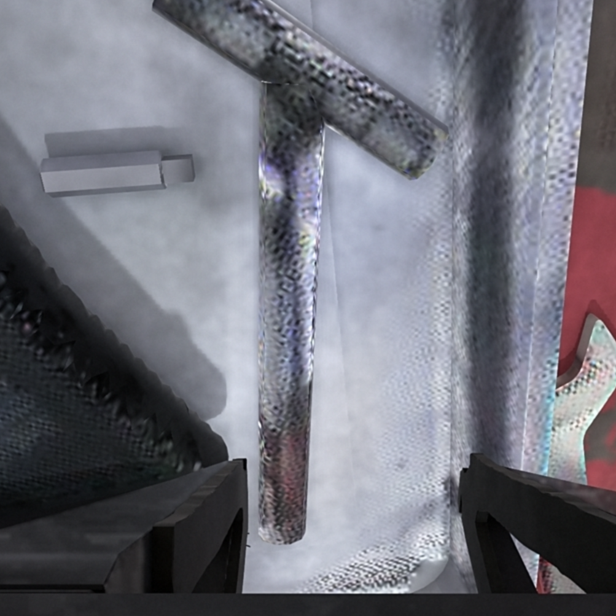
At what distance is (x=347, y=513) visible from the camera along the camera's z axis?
0.241 meters

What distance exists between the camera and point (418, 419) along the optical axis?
0.226m

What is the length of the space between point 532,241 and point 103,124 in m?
0.121

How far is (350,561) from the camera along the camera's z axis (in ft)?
0.834

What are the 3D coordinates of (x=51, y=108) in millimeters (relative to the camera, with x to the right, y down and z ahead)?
(-70, -55, 166)

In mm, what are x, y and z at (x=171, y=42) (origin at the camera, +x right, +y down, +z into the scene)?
(-37, -71, 162)

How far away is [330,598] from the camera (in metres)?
0.053

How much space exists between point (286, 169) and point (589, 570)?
0.390 ft

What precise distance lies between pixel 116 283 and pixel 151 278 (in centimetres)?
1.1

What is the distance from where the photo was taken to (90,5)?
0.157 m

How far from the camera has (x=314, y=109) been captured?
158 millimetres

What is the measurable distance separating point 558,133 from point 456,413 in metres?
0.109

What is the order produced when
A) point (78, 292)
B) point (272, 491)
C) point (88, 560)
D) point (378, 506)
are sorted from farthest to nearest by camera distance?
point (378, 506)
point (272, 491)
point (78, 292)
point (88, 560)

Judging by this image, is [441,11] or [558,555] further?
[441,11]

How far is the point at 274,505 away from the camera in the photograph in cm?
21.8

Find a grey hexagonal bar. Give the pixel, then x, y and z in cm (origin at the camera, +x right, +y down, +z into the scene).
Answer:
(135,168), at (-4.7, -3.8, 16.5)

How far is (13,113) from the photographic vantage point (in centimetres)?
16.6

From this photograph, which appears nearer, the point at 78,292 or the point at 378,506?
the point at 78,292
